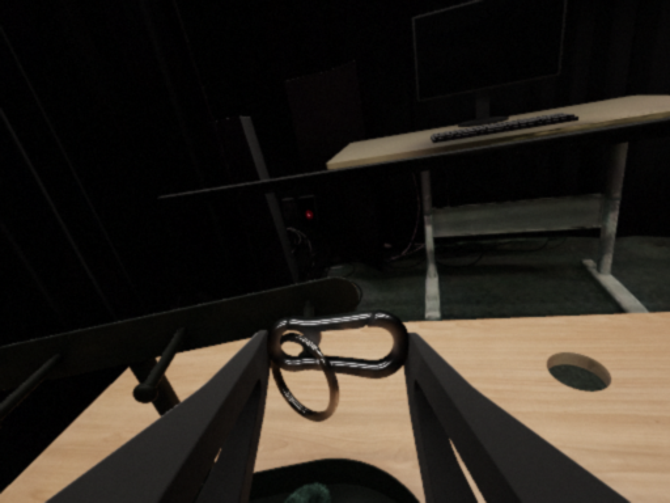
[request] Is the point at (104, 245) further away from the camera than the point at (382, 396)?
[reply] Yes.
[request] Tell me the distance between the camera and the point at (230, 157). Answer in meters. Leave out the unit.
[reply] 1.39
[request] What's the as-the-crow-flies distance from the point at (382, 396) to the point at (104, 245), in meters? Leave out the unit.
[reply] 1.38
